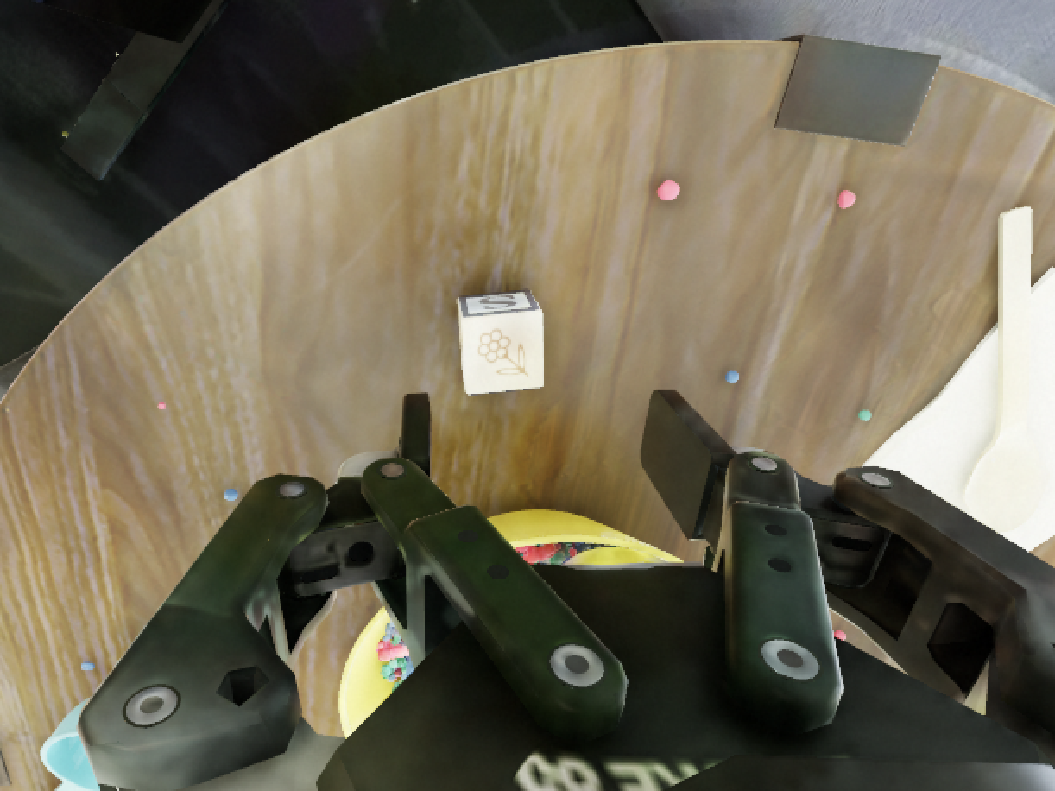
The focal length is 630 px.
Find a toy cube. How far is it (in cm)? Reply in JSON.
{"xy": [494, 337], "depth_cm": 23.0}
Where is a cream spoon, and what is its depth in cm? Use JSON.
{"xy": [1023, 486], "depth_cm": 29.7}
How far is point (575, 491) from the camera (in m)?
0.297
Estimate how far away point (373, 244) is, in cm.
24.2
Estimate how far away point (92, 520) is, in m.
0.294
